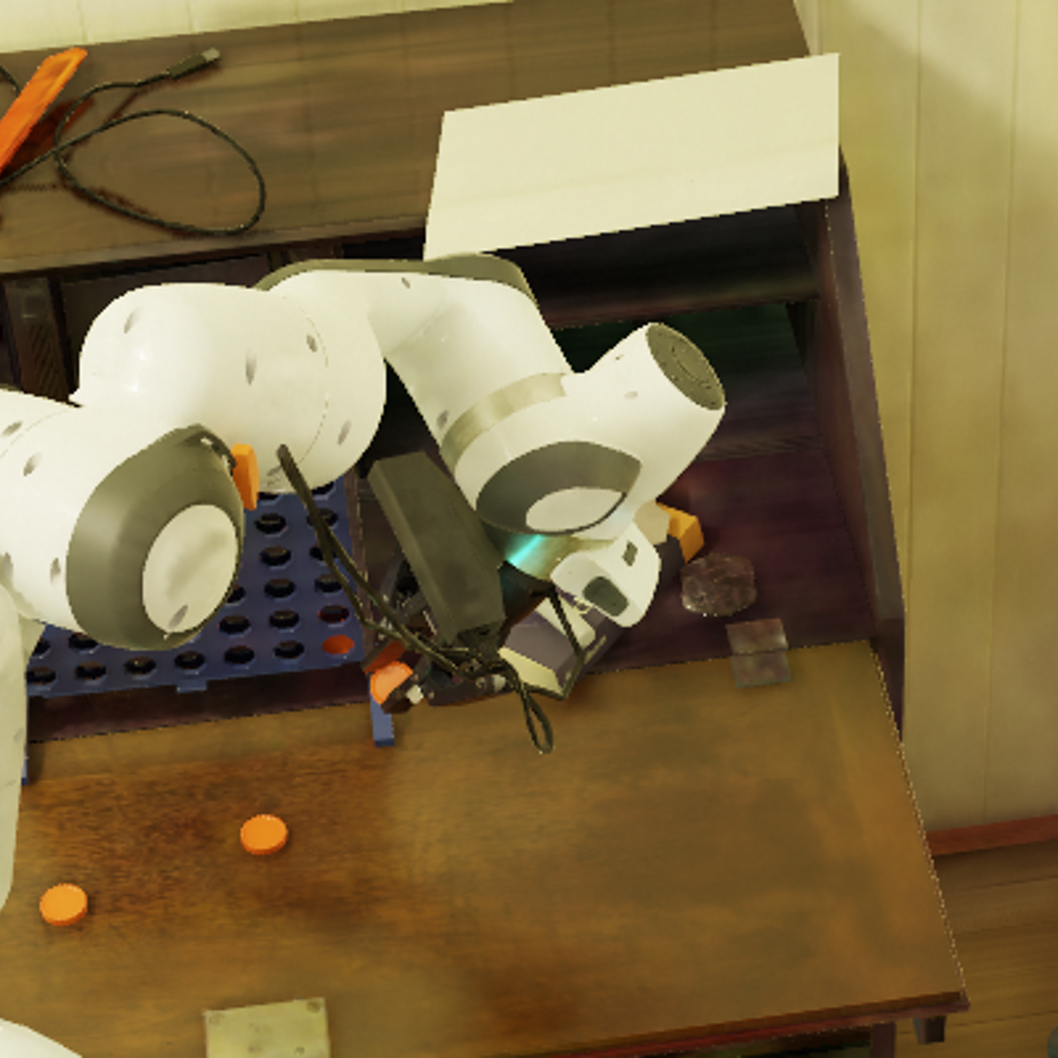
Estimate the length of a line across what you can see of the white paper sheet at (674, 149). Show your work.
Actual span ~ 30.7 cm
Edges: (434, 186), (838, 124)
Span in pixels = sqrt((838 - 434)**2 + (186 - 124)**2) = 409 px
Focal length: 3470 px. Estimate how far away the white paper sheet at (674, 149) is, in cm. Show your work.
Distance from the camera = focal length * actual span / span in pixels = 3470 * 30.7 / 409 = 260.5 cm
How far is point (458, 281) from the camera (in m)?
2.13
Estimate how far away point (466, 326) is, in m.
2.13
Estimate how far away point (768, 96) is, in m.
2.63
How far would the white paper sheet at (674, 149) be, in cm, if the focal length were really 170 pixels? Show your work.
Distance from the camera = focal length * actual span / span in pixels = 170 * 30.7 / 409 = 12.8 cm
